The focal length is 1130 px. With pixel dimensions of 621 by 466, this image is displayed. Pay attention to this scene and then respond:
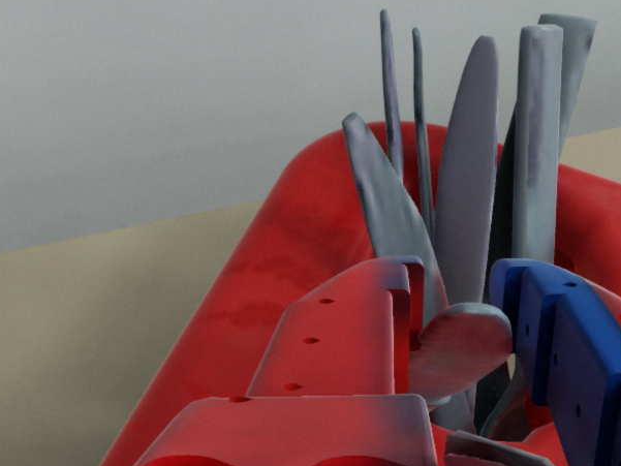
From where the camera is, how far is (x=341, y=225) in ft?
0.666

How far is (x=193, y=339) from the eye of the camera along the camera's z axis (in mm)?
178

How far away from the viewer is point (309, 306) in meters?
0.120

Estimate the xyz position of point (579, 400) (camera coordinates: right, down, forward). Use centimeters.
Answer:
(2.8, 1.7, 11.6)

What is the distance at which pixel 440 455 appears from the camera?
0.168 metres

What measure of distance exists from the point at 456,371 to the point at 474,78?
0.072 meters

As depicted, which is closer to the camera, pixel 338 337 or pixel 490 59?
pixel 338 337

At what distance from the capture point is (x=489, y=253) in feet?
0.725

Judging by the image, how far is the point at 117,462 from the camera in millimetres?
159

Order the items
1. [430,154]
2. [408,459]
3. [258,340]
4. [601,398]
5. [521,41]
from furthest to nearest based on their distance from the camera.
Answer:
[430,154] > [521,41] > [258,340] > [601,398] > [408,459]

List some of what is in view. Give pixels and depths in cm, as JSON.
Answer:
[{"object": "grey knife", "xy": [468, 127], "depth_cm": 20.8}, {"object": "grey utensil", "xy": [541, 188], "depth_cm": 21.0}]

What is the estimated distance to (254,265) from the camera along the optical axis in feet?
0.629

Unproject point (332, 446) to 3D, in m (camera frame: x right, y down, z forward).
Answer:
(0.001, 0.013, 0.070)

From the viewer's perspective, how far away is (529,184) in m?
0.208

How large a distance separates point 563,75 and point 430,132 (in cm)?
3.0

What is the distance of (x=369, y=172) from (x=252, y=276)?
0.092 feet

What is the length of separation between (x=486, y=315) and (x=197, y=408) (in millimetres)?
49

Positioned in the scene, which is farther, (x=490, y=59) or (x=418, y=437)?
(x=490, y=59)
